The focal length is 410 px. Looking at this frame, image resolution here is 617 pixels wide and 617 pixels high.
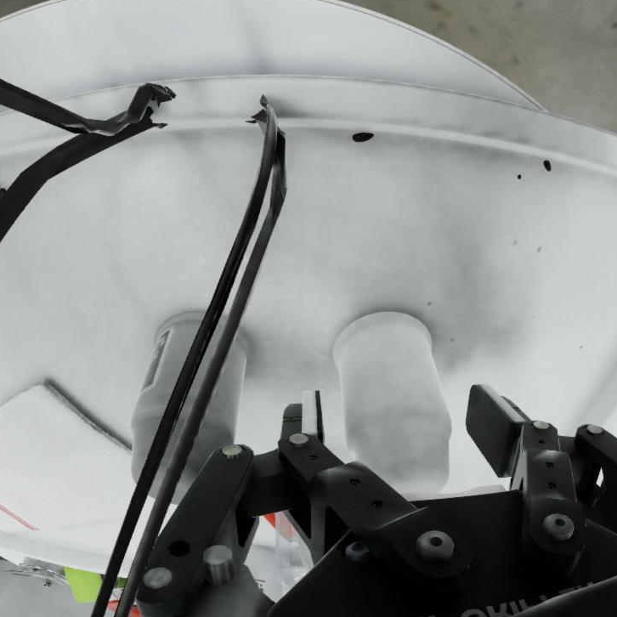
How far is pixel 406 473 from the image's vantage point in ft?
0.391

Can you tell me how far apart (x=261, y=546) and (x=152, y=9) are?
0.380 meters

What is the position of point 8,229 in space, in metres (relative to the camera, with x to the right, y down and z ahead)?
(-0.071, -0.021, 0.080)

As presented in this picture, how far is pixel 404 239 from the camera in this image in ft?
0.494

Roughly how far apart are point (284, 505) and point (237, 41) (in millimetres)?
142

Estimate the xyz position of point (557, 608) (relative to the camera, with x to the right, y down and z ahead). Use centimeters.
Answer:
(2.6, 3.0, 2.9)

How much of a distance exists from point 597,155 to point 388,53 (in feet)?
0.242

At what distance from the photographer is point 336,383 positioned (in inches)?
7.74

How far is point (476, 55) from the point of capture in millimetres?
696

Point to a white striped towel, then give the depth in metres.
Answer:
(26, 439), 0.223 metres

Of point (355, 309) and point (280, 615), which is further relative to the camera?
point (355, 309)

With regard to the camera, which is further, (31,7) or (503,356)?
(503,356)

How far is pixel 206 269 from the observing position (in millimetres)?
157

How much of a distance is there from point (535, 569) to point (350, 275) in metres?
0.121

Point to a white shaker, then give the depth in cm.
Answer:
[392,396], 13.6 cm

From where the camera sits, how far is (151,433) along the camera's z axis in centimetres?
12.5

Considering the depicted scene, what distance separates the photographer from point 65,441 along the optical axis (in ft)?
0.722

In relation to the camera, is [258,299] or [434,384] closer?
[434,384]

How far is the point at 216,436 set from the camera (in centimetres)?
13.4
